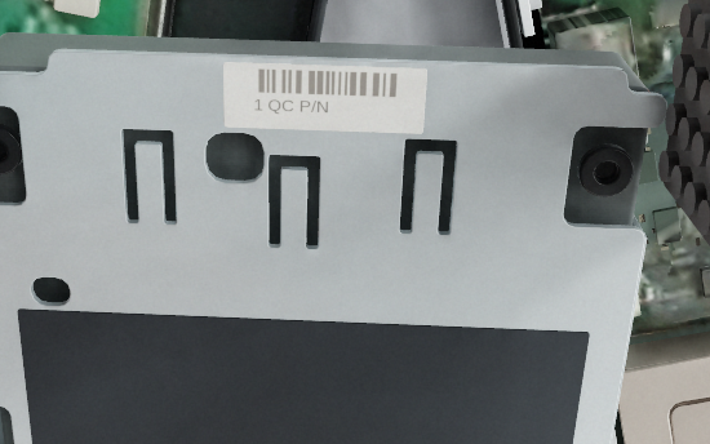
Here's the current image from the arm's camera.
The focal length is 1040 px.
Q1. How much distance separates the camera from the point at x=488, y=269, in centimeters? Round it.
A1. That's 11 cm.

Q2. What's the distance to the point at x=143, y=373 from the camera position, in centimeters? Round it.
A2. Roughly 12 cm from the viewpoint.

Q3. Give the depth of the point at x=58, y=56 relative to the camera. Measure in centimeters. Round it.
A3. The camera is 10 cm from the point at x=58, y=56.

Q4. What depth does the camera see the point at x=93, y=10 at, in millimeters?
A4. It's about 151 mm away.

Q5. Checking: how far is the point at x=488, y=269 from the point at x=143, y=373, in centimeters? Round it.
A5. It comes to 4 cm.

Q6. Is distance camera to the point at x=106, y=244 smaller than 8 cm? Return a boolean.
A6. false

